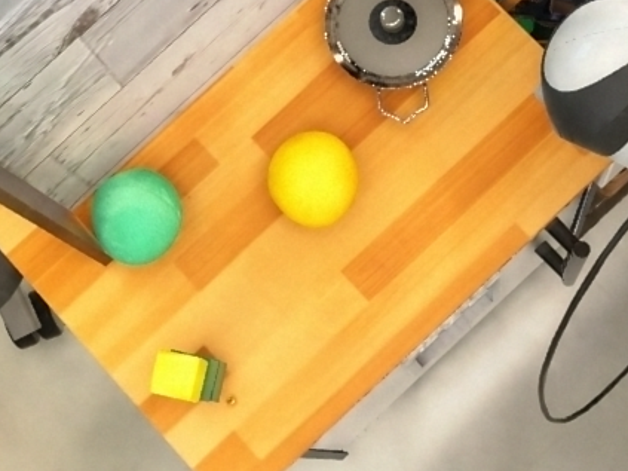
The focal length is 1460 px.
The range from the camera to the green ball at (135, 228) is 103 cm.
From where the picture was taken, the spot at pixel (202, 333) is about 107 cm away.
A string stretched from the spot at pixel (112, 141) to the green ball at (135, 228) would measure 7 cm.
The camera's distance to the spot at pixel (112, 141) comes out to 104 cm.
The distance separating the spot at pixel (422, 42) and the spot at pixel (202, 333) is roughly 27 cm.
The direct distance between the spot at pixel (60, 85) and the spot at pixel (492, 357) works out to 82 cm.
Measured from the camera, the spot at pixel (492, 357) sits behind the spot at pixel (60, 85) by 71 cm.
